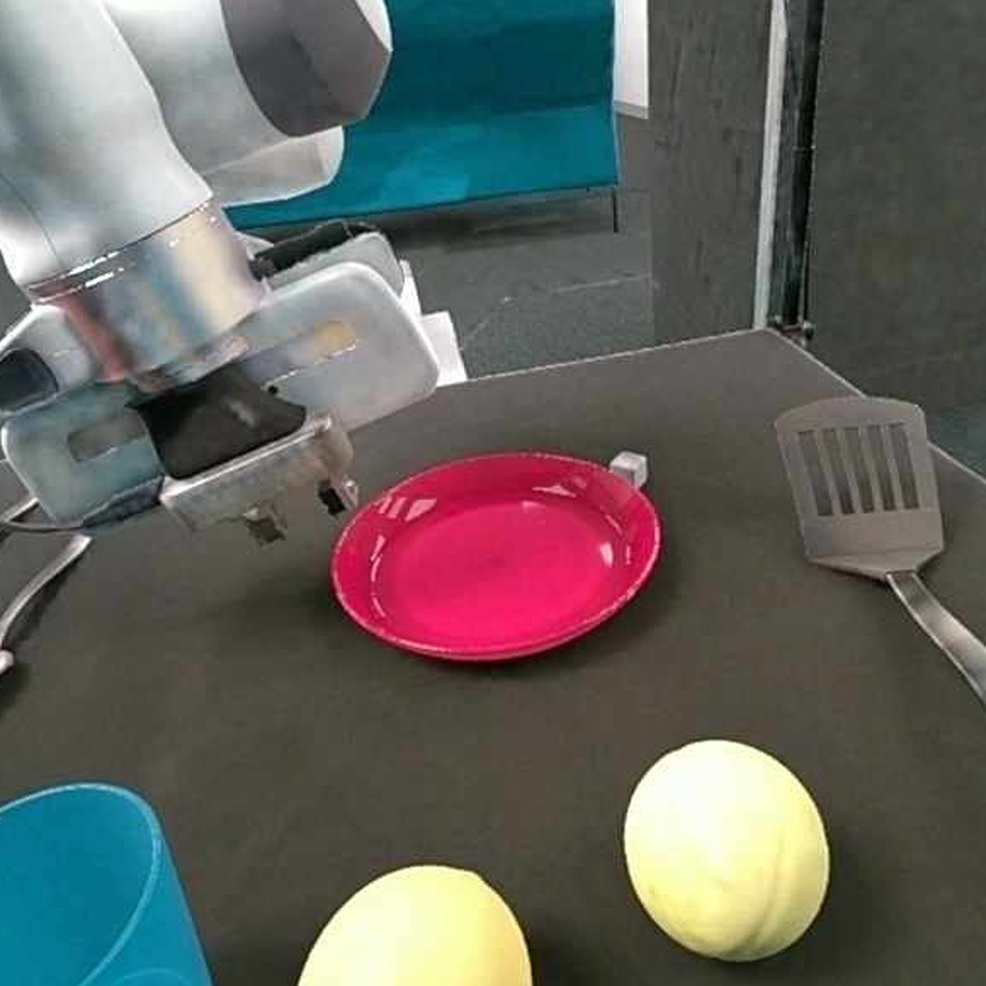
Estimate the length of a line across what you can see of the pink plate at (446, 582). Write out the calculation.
True size ≈ 18.3 cm
Edges: (334, 556), (656, 556)
Size in the image = 656 − 334 = 322 px
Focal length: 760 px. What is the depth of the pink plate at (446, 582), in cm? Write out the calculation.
Depth = focal length × true size ÷ size in the image = 760 × 18.3 ÷ 322 = 43.2 cm
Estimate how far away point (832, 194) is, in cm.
137.6
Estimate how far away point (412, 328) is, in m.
0.360
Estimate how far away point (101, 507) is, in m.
0.358
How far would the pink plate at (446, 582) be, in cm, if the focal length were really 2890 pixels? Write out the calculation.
Depth = focal length × true size ÷ size in the image = 2890 × 18.3 ÷ 322 = 164.2 cm
